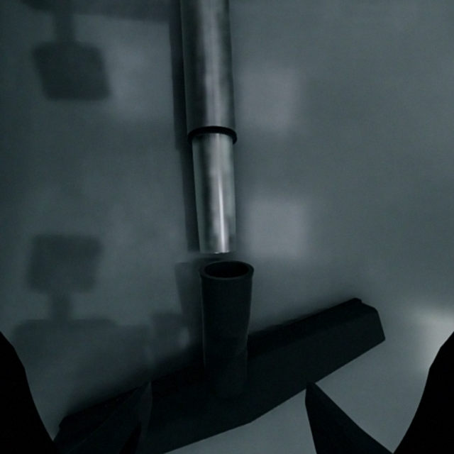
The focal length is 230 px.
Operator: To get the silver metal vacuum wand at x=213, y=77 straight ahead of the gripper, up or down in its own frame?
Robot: up
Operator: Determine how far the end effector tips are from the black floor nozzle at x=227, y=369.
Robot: 6.0 centimetres
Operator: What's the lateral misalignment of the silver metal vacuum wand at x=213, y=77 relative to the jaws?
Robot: left 1.1 centimetres
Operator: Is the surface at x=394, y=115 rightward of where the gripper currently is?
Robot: yes
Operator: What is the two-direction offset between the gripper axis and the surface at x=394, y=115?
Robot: right 17.6 centimetres, then up 16.3 centimetres
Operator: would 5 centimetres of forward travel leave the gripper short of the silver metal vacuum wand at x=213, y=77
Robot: yes
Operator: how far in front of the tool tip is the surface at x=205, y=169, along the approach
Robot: 8.8 centimetres
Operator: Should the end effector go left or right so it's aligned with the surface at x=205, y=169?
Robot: left
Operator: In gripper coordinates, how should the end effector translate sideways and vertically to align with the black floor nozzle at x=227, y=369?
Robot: left 0.1 centimetres, then down 3.6 centimetres
